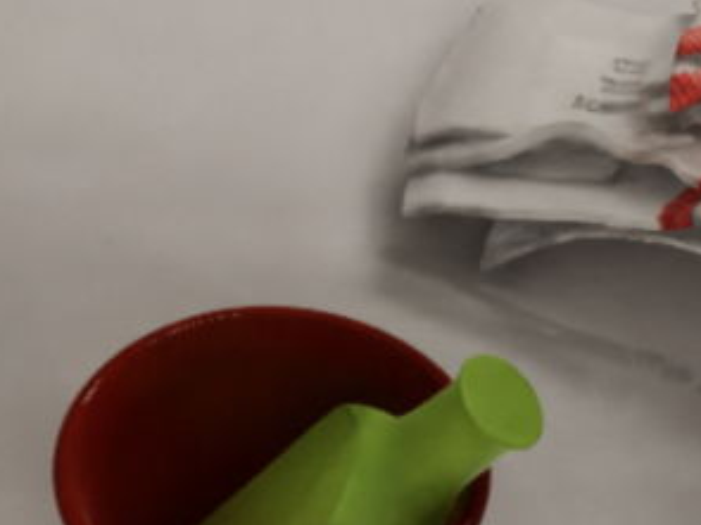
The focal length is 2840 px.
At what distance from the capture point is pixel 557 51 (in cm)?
78.1

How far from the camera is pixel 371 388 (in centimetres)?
62.8

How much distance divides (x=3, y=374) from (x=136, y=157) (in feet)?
0.290

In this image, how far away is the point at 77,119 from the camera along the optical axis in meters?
0.796

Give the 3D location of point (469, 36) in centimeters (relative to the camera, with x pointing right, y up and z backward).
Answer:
(3.3, 6.3, -79.4)

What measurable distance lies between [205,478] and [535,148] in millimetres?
150

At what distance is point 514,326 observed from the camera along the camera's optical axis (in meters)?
0.742

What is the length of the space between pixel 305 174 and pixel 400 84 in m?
0.047

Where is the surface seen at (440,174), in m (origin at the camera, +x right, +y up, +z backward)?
(0.024, 0.023, -0.753)

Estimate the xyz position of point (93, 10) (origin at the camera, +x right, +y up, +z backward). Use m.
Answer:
(-0.075, 0.073, -0.831)

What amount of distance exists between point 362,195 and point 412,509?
20.5 centimetres

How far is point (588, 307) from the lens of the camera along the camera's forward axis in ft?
2.454

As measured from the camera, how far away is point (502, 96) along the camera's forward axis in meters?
0.765

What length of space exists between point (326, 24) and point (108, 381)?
24.3cm

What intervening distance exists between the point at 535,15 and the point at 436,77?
0.120 feet

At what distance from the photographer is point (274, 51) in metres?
0.820

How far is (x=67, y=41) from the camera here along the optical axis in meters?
0.820

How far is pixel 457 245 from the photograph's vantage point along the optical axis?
0.763 metres
